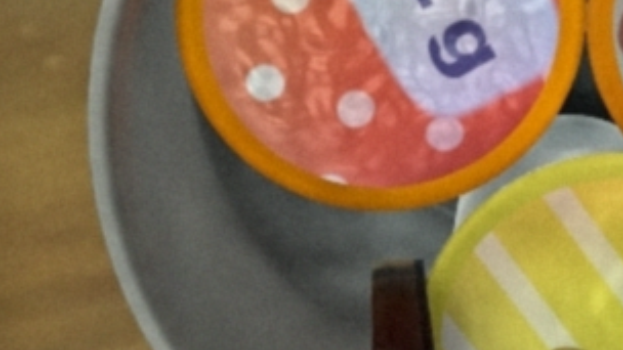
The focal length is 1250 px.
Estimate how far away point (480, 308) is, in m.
0.160
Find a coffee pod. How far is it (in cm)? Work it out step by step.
Position in the image: (439, 17)
Endpoints: (176, 19), (586, 19)
Span in pixels = 586 - 176 = 410 px
True span ≈ 5.1 cm
Depth = focal length × true span / span in pixels = 1250 × 5.1 / 410 = 15.5 cm
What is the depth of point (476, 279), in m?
0.159
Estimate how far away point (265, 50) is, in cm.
15.6
